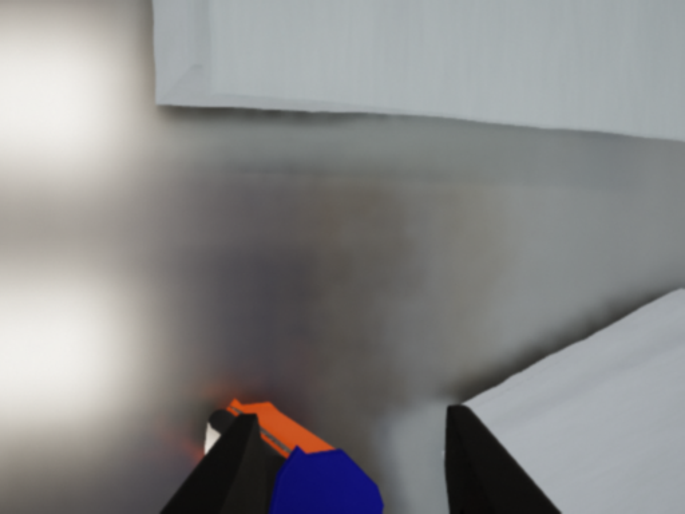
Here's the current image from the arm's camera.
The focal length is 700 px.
planar TCP move to the point at [331, 86] (centimetres; use signs: + is left and down)	(0.4, -1.5)
the point at [400, 300] left/right of gripper	right
hand lateral shift for the point at [559, 222] (centimetres; positive means left)	-10.3
distance camera to the point at [559, 222] (centimetres)	33.1
